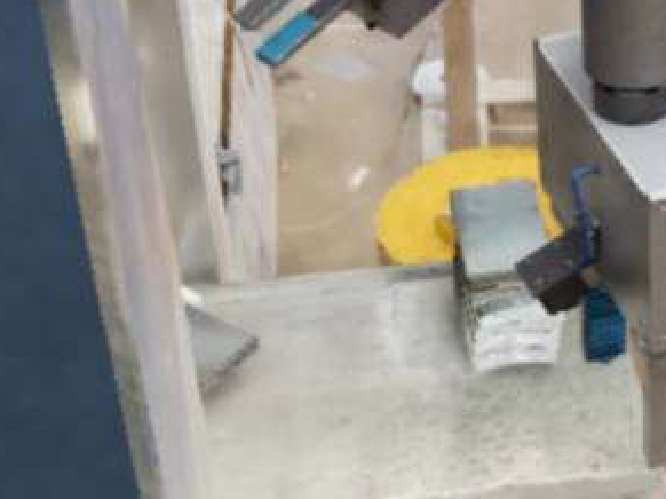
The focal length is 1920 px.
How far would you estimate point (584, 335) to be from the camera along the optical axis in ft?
3.17

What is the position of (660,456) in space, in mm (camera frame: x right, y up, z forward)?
(156, -99, 903)

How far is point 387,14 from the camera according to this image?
1.43 meters

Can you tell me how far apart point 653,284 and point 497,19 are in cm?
243.0

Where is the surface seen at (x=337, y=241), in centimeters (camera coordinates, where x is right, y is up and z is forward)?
(0.7, 1.1, 272.0)

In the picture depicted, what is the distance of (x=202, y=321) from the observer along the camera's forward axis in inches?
58.18

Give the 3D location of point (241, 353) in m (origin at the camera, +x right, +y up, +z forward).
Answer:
(-0.069, -0.078, 1.447)

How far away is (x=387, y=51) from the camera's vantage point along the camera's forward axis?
10.311ft

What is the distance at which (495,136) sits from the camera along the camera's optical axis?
2.91 m

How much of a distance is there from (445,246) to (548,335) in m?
0.65

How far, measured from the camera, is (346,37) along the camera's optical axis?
3.19 meters

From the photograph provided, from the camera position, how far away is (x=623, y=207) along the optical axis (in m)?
0.82

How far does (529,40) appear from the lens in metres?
3.14

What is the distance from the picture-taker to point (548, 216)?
2109 millimetres
